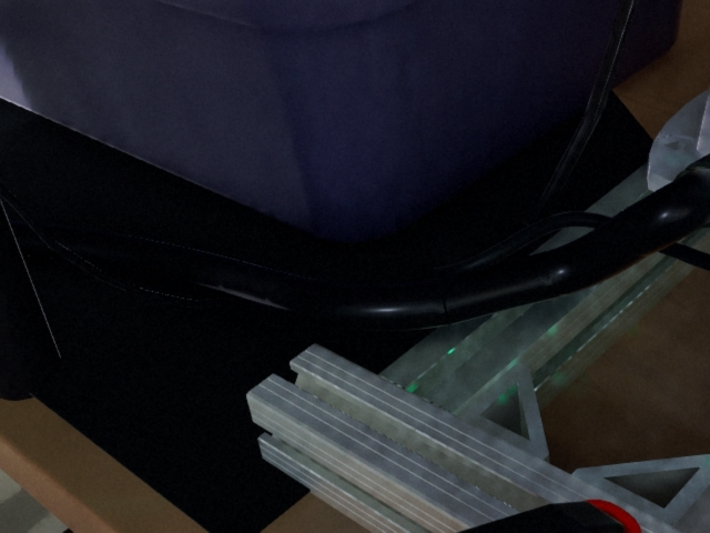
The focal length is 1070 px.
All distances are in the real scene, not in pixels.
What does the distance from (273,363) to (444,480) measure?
14.0 centimetres

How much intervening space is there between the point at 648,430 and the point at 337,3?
217mm

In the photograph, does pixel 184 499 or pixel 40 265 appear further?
pixel 40 265

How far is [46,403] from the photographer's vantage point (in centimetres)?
47.3

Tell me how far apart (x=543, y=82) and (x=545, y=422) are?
231 millimetres

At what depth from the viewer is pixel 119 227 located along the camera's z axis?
0.595 meters

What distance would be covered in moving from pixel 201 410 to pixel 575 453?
15.8cm

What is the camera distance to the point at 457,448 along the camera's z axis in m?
0.367

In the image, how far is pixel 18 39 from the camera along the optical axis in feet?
2.235

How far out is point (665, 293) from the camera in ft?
1.567

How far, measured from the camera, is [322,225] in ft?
1.777

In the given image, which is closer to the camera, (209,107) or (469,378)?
(469,378)

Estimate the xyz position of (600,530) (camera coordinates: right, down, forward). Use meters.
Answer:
(0.069, 0.074, 0.298)

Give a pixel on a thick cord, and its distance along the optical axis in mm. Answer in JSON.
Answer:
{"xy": [566, 261], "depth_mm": 405}

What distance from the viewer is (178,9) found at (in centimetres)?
52.1

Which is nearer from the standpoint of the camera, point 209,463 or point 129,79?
point 209,463

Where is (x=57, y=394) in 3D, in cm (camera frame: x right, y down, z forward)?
(-13.3, 5.7, 47.8)

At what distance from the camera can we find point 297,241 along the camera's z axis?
55.7cm

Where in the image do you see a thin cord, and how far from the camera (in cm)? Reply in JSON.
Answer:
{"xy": [545, 227], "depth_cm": 41.5}
